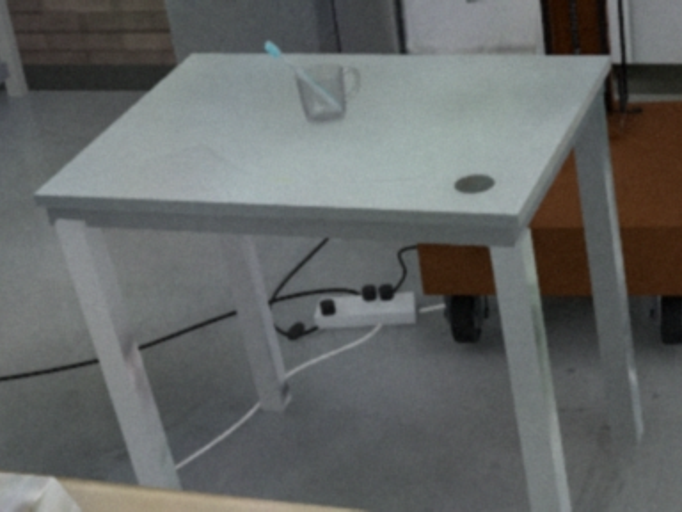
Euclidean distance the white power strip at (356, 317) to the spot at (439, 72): 0.91 m.
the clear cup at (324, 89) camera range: 2.74 m.
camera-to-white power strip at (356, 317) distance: 3.71 m.
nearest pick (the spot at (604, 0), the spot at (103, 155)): The spot at (103, 155).
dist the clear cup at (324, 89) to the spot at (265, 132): 0.13 m.
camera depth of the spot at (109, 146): 2.84 m.
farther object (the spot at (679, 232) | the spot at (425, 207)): The spot at (679, 232).
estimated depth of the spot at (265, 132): 2.80 m.
